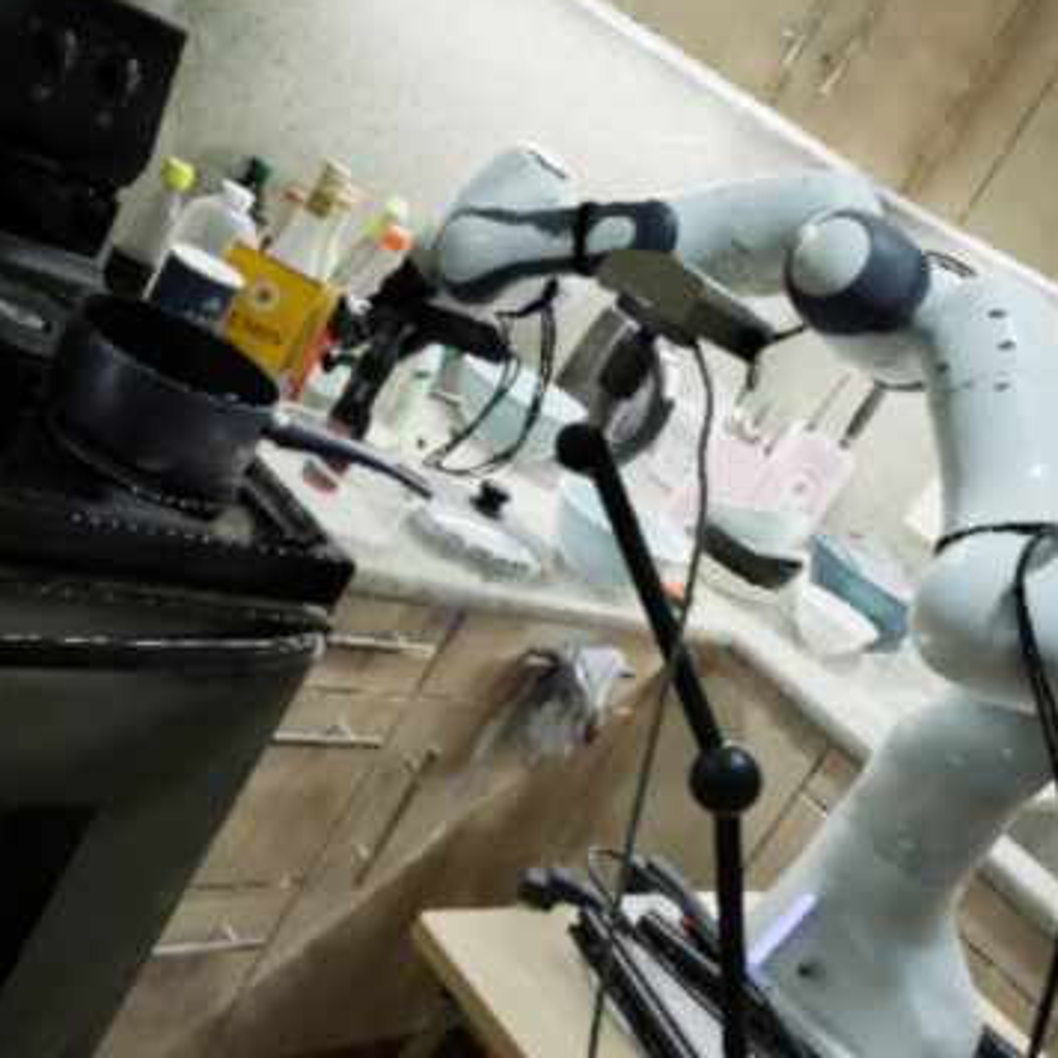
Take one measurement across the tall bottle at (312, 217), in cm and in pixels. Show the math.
True size ≈ 9.6 cm
Opposite edges: (288, 267), (326, 190)
Apparent size = √((326 − 288)² + (267 − 190)²) = 86 px
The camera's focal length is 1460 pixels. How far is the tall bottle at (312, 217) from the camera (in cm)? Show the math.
Distance from the camera = focal length × true size ÷ apparent size = 1460 × 9.6 ÷ 86 = 163.0 cm
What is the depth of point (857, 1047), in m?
1.079
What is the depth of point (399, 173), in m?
1.956
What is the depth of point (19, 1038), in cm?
134.7
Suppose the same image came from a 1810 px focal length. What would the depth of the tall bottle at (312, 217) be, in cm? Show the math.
Distance from the camera = focal length × true size ÷ apparent size = 1810 × 9.6 ÷ 86 = 202.0 cm
